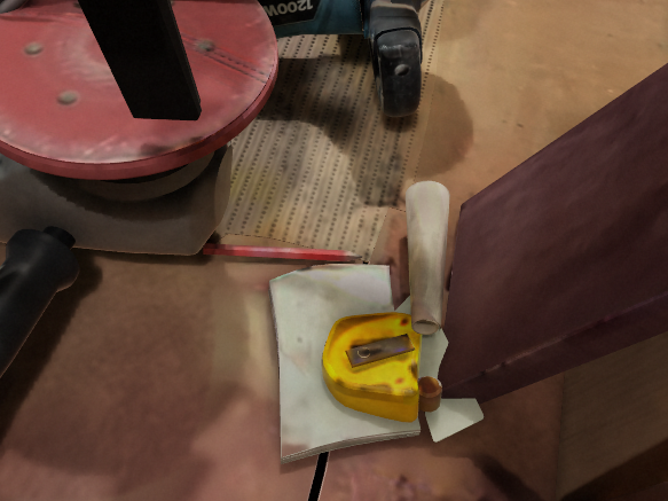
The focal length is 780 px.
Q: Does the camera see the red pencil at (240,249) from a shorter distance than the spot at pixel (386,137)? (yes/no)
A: yes
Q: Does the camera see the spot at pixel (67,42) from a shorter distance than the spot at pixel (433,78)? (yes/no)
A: yes
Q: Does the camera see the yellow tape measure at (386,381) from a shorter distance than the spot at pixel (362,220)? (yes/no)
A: yes
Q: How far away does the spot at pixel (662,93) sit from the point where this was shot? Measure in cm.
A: 38.1 cm
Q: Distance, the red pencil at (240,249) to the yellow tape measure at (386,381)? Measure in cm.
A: 12.8 cm
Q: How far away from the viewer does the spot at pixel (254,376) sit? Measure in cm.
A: 43.1 cm
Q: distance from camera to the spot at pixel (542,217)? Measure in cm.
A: 41.7 cm
